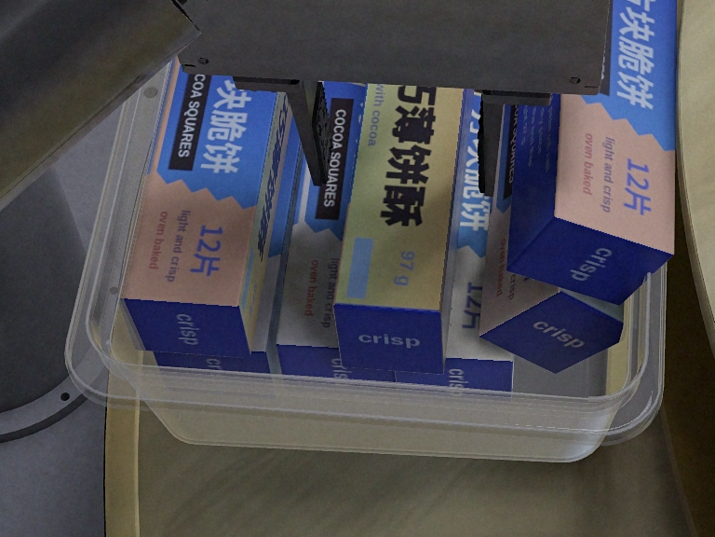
(1) Quick one: pixel 419,93 nearer the lens than pixel 334,64? Write 1 for yes and 0 for no.
Solution: 0
(2) Need depth of the clear plastic bin located at 111,344 from the camera. Use a full sentence.
Solution: From the viewpoint of this photo, the clear plastic bin located at 111,344 is 72.0 centimeters away.
(3) Can you tell how far pixel 354,218 is from the camera? Tell me briefly.
Solution: The depth at pixel 354,218 is 74.4 centimeters.
(4) Compare the depth of pixel 265,68 and pixel 303,293; which is closer to the camera? Use a full sentence.
Solution: Pixel 265,68 and pixel 303,293 differ in depth, and the closer of them is pixel 265,68.
(5) does pixel 336,322 sit closer to the lens than pixel 325,28 does
Write 1 for yes and 0 for no.
Solution: 0
